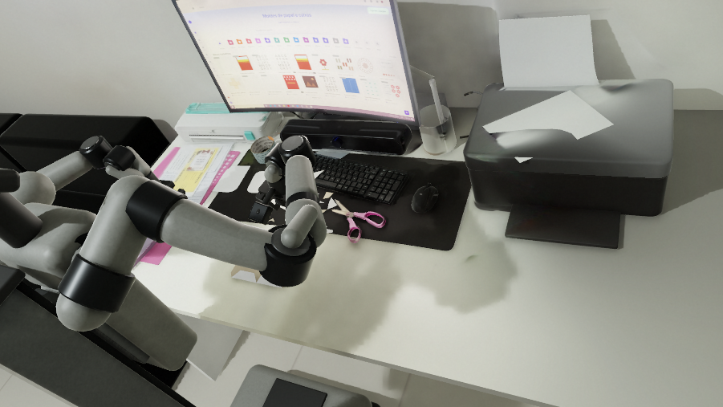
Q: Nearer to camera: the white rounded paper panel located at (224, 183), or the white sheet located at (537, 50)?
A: the white sheet
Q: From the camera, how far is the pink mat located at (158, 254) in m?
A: 1.459 m
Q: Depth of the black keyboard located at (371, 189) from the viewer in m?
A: 1.349 m
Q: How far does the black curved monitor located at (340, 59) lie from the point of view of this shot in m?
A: 1.272 m
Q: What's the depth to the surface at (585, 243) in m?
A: 1.065 m
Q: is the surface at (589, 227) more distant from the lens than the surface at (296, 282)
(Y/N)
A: Y
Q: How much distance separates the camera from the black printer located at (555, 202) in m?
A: 1.136 m
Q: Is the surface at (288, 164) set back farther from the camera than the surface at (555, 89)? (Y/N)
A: N
